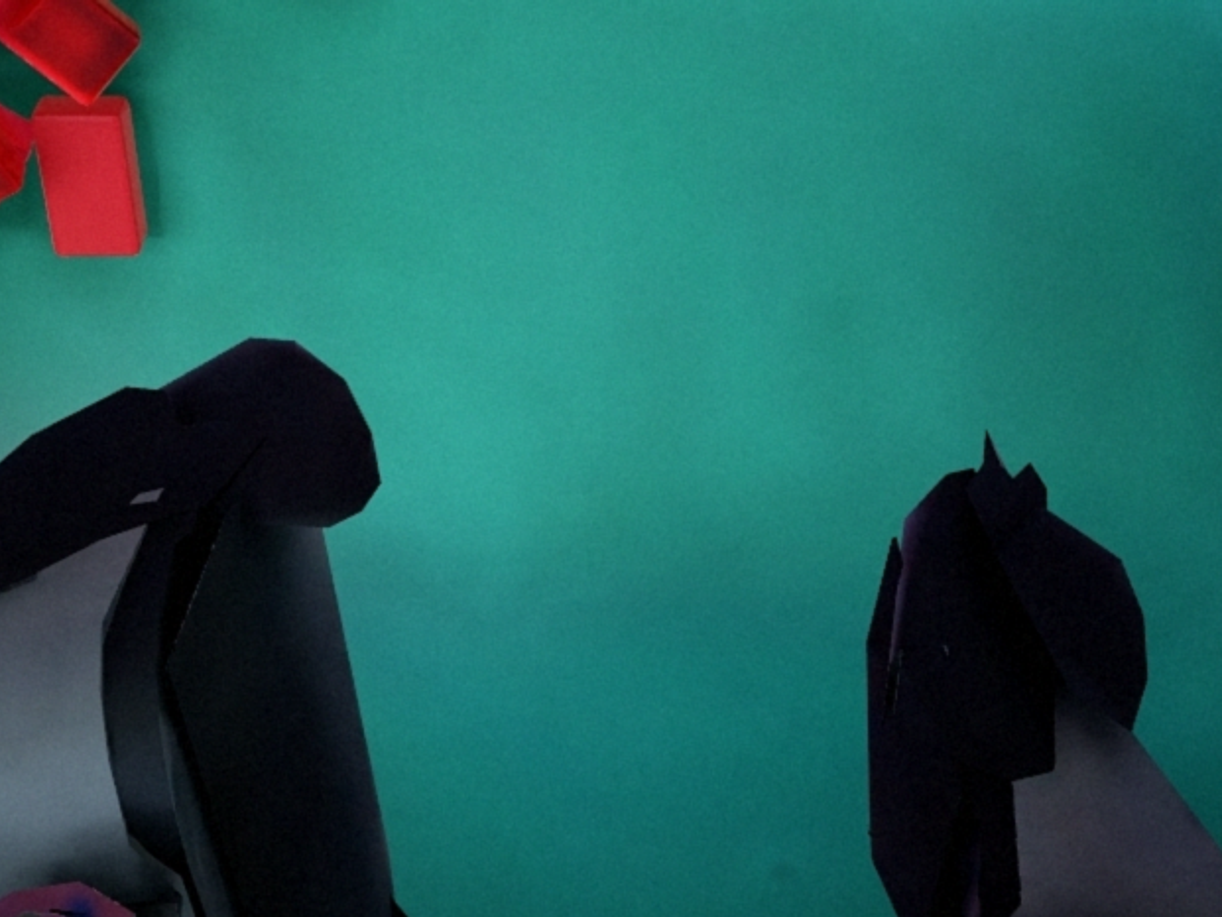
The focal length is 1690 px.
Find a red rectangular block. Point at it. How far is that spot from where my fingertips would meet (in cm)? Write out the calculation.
Where the fingertips would meet: pixel (630, 553), depth ≈ 13.1 cm
Red rectangular block: pixel (113, 217), depth ≈ 23.5 cm
Forward = object depth − fingertip depth = 23.5 − 13.1 = 10.4 cm
Right of the fingertips ≈ -7.6 cm
Down from the fingertips ≈ -4.8 cm
Distance = √(forward² + right² + down²) = √(10.4² + (-7.6)² + (-4.8)²) = 13.7 cm
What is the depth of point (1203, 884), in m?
0.098
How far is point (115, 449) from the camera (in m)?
0.093
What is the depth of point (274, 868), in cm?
10.3
